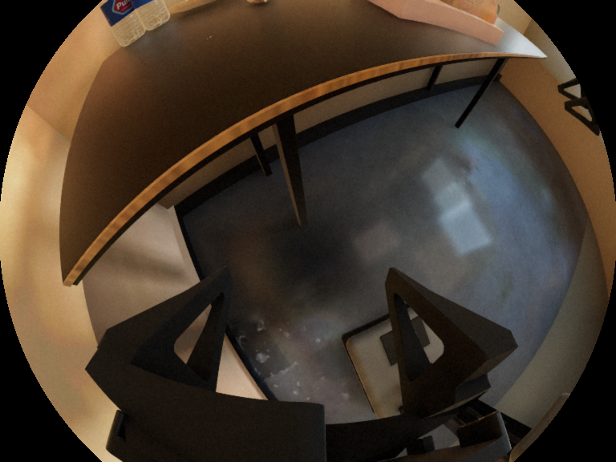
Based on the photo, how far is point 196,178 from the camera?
101.3 centimetres

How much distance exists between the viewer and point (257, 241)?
3.548 feet

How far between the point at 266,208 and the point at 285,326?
613 millimetres

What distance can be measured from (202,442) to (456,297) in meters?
1.296

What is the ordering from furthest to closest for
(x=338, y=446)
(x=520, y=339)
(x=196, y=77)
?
1. (x=520, y=339)
2. (x=196, y=77)
3. (x=338, y=446)

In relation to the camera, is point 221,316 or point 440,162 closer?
point 221,316

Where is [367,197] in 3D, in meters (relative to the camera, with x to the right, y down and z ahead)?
(0.325, -0.181, 1.121)

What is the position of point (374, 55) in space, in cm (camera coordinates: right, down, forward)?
(5.5, -14.5, 12.8)

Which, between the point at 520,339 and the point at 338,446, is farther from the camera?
the point at 520,339

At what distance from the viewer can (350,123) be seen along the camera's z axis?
1240mm

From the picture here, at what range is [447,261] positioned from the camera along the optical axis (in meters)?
1.004

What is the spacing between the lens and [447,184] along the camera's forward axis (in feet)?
3.698

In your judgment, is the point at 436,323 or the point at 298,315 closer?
the point at 436,323

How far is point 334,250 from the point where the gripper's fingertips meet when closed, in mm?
948

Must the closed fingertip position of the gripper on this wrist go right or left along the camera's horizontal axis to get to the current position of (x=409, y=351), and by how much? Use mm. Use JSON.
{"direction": "right", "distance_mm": 49}

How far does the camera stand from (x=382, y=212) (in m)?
1.094

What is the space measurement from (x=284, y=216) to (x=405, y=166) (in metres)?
0.788

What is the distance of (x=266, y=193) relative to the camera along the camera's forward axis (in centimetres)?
115.2

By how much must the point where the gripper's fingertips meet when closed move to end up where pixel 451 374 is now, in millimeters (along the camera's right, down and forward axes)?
(48, 23, -67)

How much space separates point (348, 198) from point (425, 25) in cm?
96.9

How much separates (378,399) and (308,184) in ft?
3.686

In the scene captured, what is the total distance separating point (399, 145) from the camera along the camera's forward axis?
1.212m

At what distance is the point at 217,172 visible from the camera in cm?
108.3

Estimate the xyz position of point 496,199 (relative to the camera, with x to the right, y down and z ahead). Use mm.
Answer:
(1339, -226, 1089)

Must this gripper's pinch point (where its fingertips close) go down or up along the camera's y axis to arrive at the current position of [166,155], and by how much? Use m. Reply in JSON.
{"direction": "up", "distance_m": 0.073}

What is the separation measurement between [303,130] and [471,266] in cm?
128.5

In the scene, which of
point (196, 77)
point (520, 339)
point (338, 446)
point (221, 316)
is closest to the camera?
point (338, 446)
